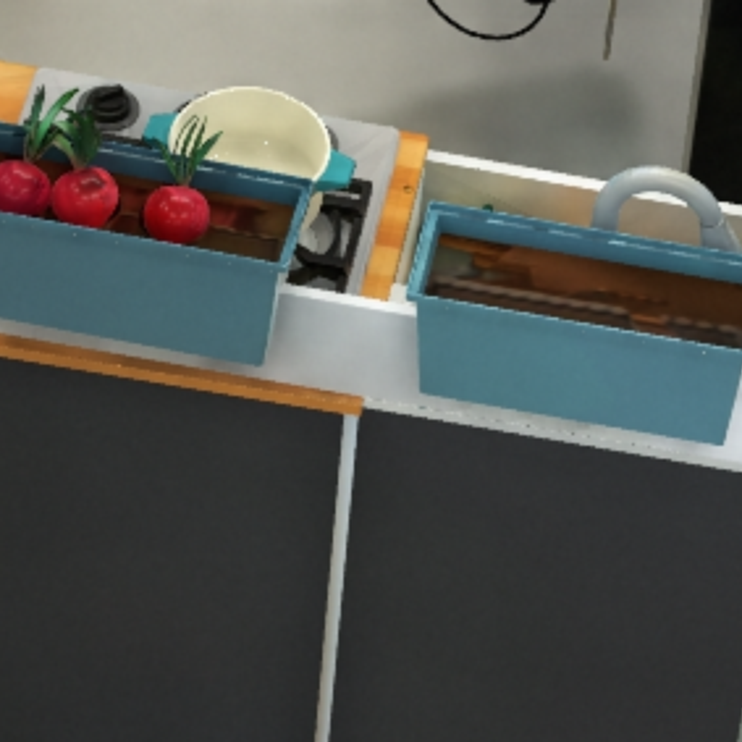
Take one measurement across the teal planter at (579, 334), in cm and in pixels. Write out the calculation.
Real span ≈ 14.3 cm
Opposite edges: (565, 418), (598, 231)
Span in the image = √((598 - 565)² + (418 - 231)²) = 190 px
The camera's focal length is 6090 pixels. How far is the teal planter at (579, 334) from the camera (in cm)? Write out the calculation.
Distance from the camera = focal length · real span / span in the image = 6090 · 14.3 / 190 = 458.4 cm
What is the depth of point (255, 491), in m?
4.71
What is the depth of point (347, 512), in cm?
471.2
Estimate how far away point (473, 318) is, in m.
4.47
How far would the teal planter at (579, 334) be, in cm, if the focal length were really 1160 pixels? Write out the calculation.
Distance from the camera = focal length · real span / span in the image = 1160 · 14.3 / 190 = 87.3 cm
